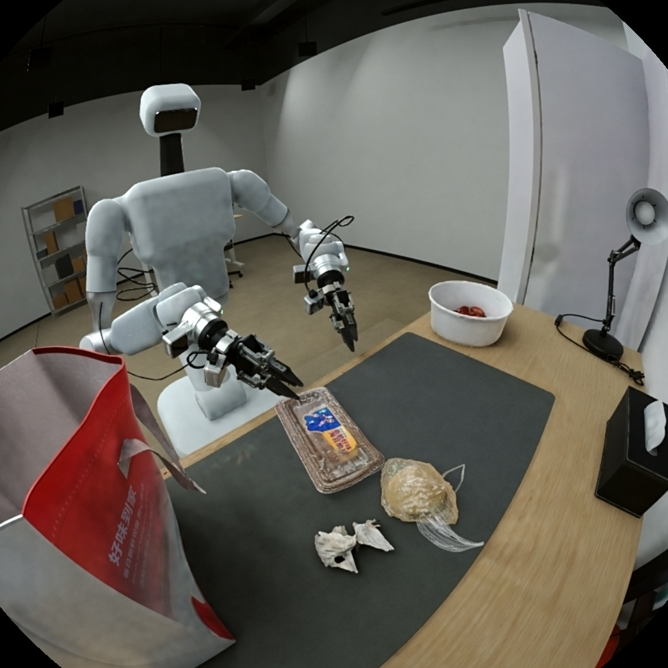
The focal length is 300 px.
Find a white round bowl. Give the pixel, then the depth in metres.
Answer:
(440, 315), 0.678 metres

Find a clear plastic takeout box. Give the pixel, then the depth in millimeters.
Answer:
[328, 467], 385 millimeters

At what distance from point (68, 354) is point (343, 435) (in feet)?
1.250

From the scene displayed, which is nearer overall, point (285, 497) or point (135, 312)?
point (285, 497)

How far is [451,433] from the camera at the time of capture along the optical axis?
0.451 meters

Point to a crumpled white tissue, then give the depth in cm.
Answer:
(328, 547), 28.2 cm

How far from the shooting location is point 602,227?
707 millimetres

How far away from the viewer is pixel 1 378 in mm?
164

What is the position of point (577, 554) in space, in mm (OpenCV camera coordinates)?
(330, 297, 220)

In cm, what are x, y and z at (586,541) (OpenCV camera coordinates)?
(35.5, 28.9, 23.1)

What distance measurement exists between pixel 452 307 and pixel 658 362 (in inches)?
25.11

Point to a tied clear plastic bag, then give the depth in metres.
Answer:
(415, 489), 0.323 metres

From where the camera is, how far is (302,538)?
1.034 feet

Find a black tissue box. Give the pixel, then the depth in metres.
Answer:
[639,427], 0.271 metres

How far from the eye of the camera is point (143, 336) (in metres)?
0.538

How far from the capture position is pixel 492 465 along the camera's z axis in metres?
0.382

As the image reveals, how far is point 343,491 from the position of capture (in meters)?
0.377

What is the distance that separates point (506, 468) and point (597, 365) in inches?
18.32

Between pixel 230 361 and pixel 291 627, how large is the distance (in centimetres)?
41.5

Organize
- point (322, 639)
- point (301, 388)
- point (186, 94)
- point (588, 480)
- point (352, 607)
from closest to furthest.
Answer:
1. point (322, 639)
2. point (352, 607)
3. point (588, 480)
4. point (186, 94)
5. point (301, 388)

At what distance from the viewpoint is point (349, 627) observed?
0.686 feet

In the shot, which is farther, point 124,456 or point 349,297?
point 349,297
